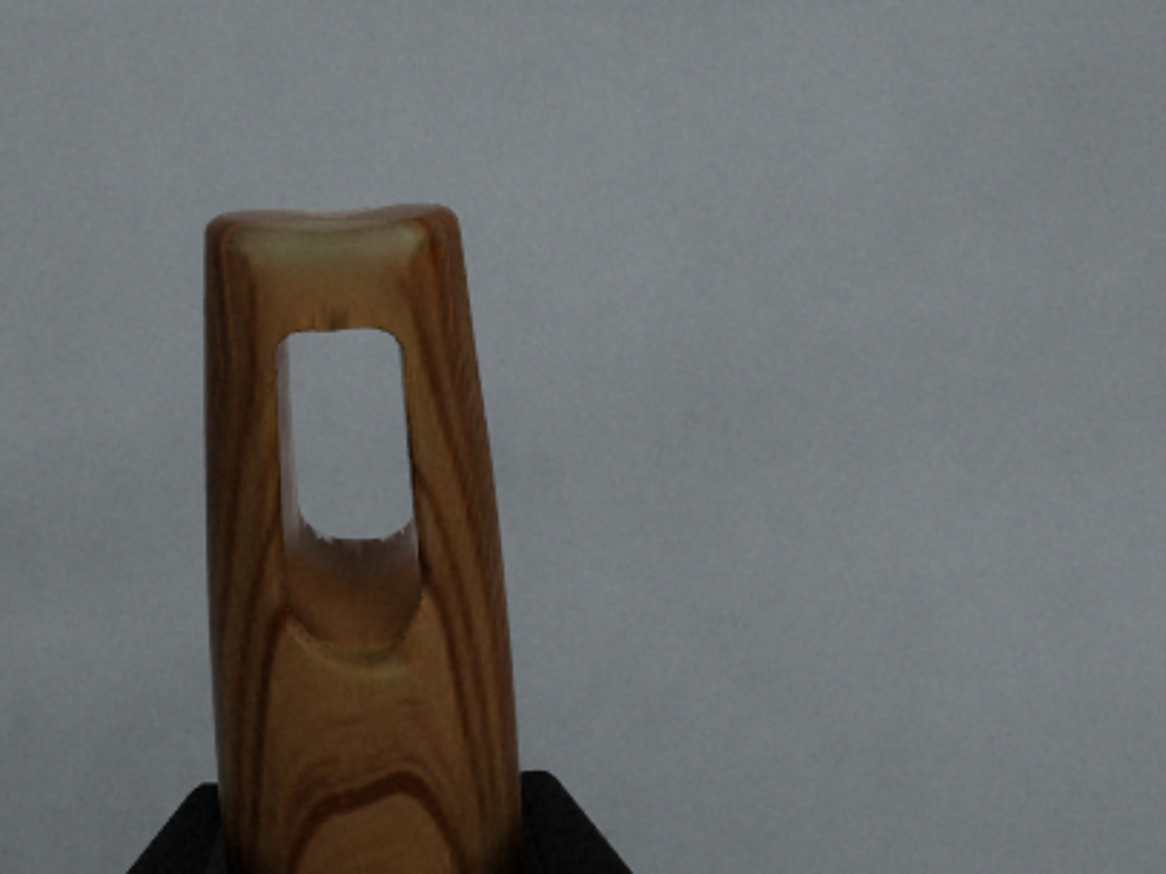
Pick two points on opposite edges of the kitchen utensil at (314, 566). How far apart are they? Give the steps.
Actual size ≈ 2.0 cm
Edges: (206, 572), (503, 556)
Size in the image = √((503 − 206)² + (572 − 556)²) = 297 px
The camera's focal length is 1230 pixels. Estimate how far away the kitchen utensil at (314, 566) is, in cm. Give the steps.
Distance from the camera = focal length × actual size / size in the image = 1230 × 2.0 / 297 = 8.3 cm
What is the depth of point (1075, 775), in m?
0.253
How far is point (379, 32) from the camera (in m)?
0.203
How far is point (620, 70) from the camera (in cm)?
21.1
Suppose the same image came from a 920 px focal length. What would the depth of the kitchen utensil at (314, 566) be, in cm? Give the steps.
Distance from the camera = focal length × actual size / size in the image = 920 × 2.0 / 297 = 6.2 cm
